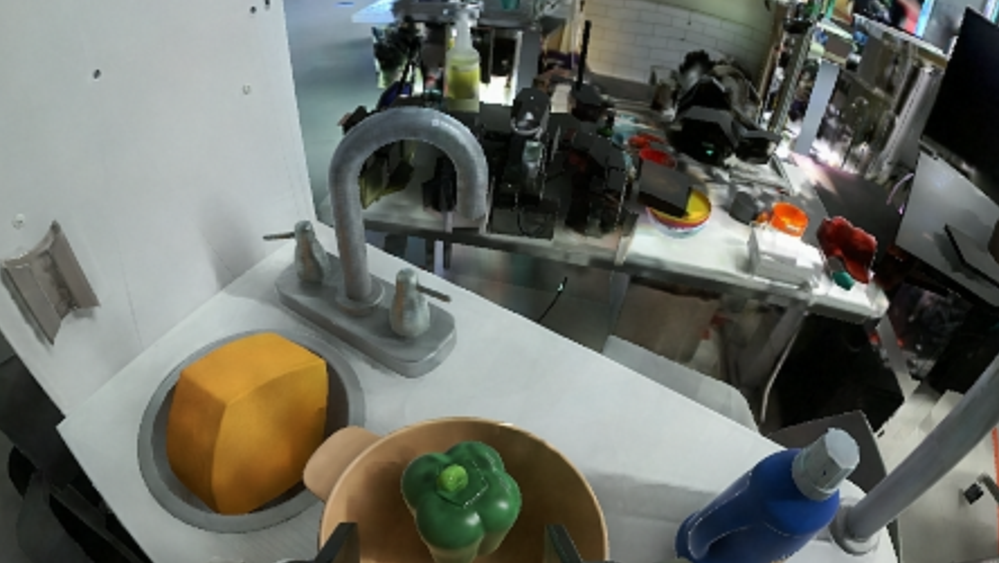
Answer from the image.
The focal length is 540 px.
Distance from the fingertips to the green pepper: 4 centimetres.
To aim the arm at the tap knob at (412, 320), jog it 3 centimetres left and 8 centimetres up.
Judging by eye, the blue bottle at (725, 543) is 22 centimetres from the camera.
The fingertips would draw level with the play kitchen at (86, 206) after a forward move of 11 centimetres.
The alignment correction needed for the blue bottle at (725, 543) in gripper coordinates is 13 centimetres right and 3 centimetres down.
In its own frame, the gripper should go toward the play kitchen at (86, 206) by 24 centimetres left and 16 centimetres up.
